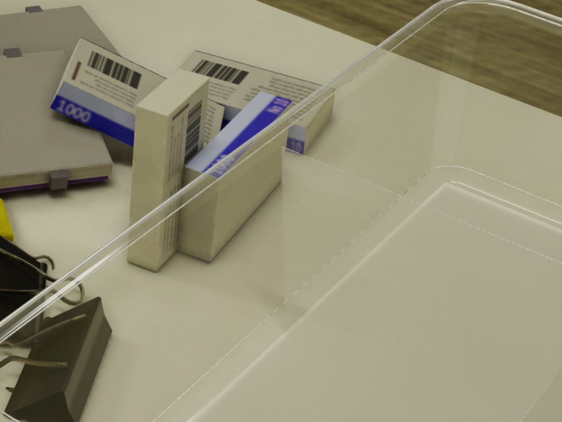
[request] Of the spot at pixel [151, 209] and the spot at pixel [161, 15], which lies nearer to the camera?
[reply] The spot at pixel [151, 209], it seems.
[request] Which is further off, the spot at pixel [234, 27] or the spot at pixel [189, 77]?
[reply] The spot at pixel [234, 27] lies farther out.
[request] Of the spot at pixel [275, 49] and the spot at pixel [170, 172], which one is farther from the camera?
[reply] The spot at pixel [275, 49] sits farther back.
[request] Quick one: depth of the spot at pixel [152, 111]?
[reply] It's 16.2 inches away.
